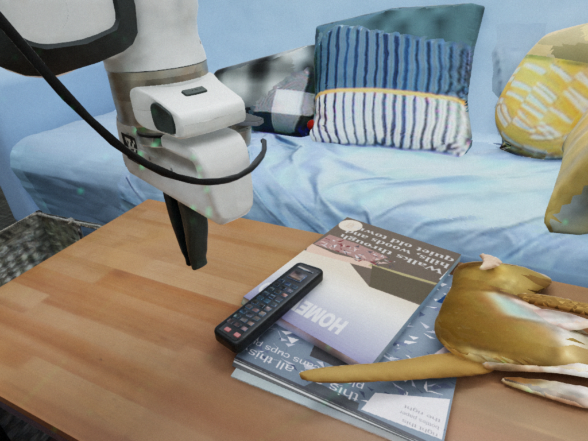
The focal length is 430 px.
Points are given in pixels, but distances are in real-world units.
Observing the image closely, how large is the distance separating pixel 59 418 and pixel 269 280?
0.952ft

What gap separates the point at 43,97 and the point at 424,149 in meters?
1.33

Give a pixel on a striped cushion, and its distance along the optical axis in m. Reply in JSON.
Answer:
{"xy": [405, 79], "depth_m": 1.136}

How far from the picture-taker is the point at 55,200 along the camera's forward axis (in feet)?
4.94

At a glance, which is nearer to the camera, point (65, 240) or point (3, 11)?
point (3, 11)

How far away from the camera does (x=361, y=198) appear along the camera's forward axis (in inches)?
37.82

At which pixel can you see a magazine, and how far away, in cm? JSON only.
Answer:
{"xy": [355, 302], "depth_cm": 55.3}

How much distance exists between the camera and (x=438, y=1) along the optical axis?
1225mm

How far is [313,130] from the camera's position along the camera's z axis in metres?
1.26

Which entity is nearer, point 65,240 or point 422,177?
point 422,177

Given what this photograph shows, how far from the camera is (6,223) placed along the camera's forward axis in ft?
6.23

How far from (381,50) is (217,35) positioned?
69.2 cm

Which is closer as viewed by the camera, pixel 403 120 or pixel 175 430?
pixel 175 430

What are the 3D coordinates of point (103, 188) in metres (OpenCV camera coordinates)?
(-0.583, -0.099, 1.304)

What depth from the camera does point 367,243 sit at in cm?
67.3

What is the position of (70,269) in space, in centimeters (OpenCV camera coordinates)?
(-36.3, 7.9, 69.0)

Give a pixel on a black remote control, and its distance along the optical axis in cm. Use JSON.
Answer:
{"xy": [286, 285], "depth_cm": 56.1}

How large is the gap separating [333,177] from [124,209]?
69.1 cm

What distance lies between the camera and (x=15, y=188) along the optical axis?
1554 mm

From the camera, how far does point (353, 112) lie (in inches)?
46.70
